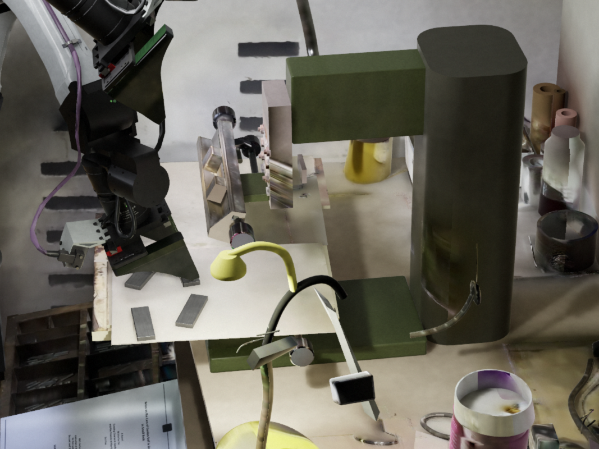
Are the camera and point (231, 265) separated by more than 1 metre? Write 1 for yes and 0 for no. 1
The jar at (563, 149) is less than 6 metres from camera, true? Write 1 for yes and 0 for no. 1
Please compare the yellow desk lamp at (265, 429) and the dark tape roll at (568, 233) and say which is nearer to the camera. The yellow desk lamp.
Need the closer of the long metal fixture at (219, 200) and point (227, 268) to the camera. Point (227, 268).
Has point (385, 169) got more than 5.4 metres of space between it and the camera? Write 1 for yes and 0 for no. 0
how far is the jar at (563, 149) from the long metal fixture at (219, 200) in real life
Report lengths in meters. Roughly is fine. 0.6 metres.
